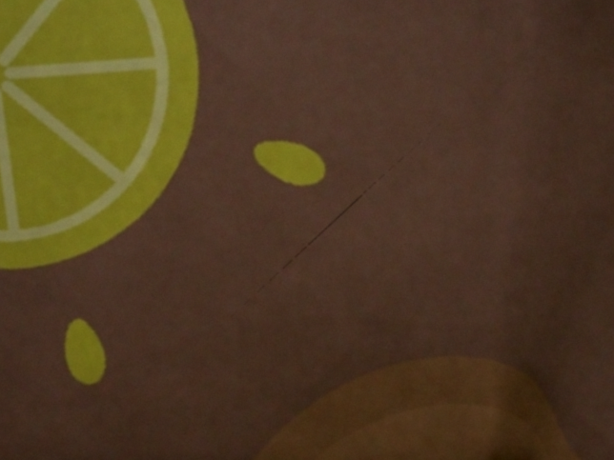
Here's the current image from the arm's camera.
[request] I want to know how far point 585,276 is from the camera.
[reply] The scene depth at point 585,276 is 12.4 centimeters.
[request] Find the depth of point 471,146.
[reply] The range from the camera to point 471,146 is 11.9 centimeters.
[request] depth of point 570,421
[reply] Along the camera's viewing axis, point 570,421 is 12.9 centimeters out.
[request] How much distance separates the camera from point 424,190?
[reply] Point 424,190 lies at roughly 12.0 centimeters from the camera.
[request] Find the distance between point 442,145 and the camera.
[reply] The range from the camera to point 442,145 is 11.9 centimeters.
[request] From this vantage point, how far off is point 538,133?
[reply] Point 538,133 lies at roughly 11.8 centimeters from the camera.
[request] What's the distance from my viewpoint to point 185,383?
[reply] The estimated depth of point 185,383 from the camera is 12.6 centimeters.
